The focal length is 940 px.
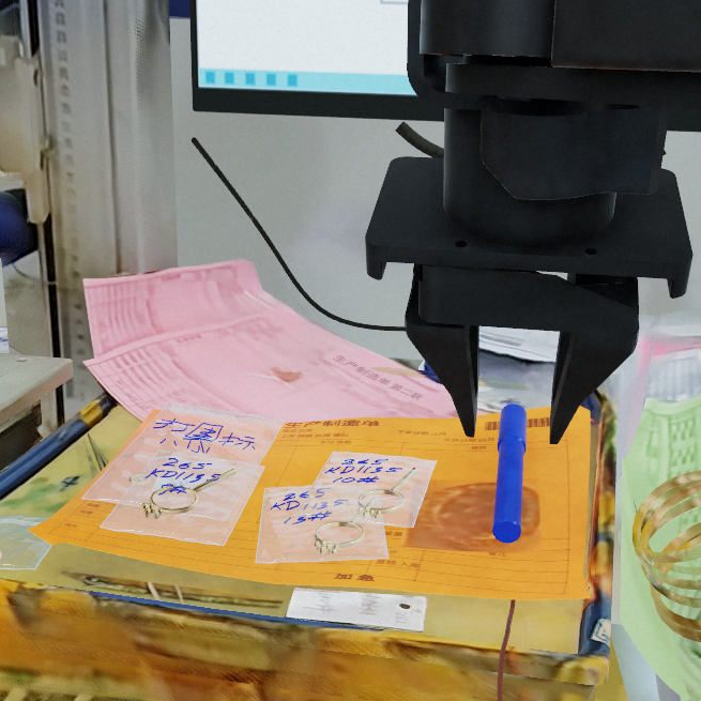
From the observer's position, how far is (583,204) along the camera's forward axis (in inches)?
11.18

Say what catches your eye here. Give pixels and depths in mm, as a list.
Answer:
- gold bangle (667, 485): 422 mm
- clear ring bag (227, 506): 397 mm

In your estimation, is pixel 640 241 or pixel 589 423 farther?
pixel 589 423

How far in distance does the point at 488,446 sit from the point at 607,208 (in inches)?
7.89

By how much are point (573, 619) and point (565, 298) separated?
0.123 m

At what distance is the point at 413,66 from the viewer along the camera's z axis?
265mm

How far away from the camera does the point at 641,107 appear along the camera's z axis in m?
0.257

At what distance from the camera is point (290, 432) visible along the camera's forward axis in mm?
483

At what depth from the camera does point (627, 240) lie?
291mm

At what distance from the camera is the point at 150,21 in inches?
22.88

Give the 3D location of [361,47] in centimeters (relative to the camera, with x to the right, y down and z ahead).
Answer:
(0.6, -17.6, 54.1)

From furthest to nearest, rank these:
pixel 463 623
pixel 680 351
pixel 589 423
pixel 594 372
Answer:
pixel 680 351 → pixel 589 423 → pixel 463 623 → pixel 594 372

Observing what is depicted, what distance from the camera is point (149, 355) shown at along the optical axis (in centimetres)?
56.0

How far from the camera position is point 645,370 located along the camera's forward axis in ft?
1.958

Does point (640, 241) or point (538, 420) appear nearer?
point (640, 241)

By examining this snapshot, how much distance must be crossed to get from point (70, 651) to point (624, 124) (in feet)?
0.871

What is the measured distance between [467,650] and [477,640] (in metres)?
0.016

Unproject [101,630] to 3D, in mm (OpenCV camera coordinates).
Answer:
(-89, 100, 347)
